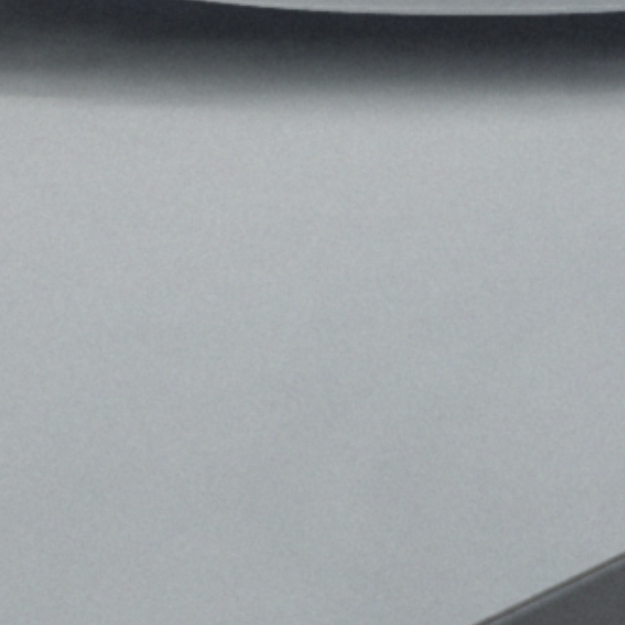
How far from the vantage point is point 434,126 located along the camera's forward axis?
449 mm

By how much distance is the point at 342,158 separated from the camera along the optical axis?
1.407 feet

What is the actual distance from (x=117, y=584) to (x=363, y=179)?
160 millimetres

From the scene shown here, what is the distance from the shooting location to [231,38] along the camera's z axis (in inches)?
20.72

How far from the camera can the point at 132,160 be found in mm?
431

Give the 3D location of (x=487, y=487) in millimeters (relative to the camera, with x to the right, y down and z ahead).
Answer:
(16, 16, 286)

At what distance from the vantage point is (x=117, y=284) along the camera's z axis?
363 millimetres

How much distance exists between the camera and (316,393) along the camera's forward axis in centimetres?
31.7

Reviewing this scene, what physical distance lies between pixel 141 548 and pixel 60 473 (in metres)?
0.024

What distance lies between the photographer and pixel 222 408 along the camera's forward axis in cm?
31.3

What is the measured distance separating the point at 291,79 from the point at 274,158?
60mm

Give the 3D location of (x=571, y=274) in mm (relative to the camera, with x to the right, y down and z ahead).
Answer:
(31, -4, 362)

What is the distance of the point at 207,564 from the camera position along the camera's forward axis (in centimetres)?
26.7

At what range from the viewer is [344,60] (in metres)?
0.503

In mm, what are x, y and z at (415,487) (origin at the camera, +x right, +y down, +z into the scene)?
(10, 16, 286)
